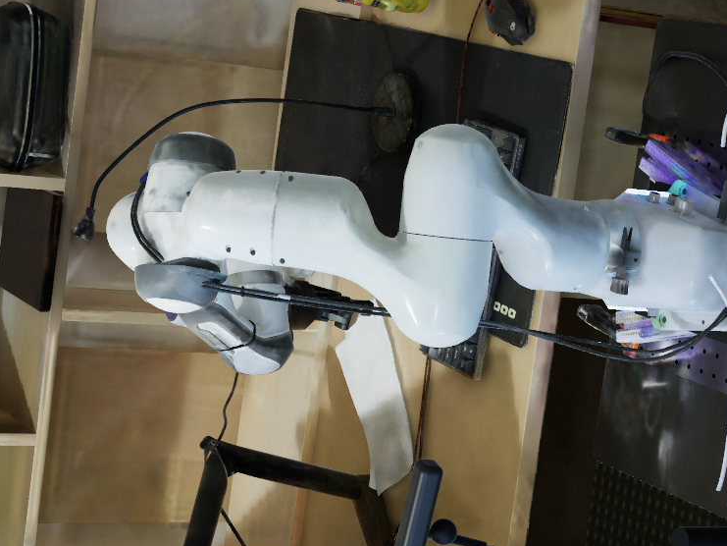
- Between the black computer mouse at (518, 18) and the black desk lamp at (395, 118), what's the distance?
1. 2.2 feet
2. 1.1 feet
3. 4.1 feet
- 2. 1.1 feet
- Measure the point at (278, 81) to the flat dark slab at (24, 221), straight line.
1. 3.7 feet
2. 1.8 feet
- 2. 1.8 feet
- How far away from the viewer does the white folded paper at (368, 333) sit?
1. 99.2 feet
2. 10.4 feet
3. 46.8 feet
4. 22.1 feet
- 2. 10.4 feet
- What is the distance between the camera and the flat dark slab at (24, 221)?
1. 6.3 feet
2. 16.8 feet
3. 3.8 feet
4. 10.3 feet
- 4. 10.3 feet
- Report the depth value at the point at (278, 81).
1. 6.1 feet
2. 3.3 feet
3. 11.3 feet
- 3. 11.3 feet
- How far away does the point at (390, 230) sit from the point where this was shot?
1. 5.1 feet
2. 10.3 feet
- 2. 10.3 feet
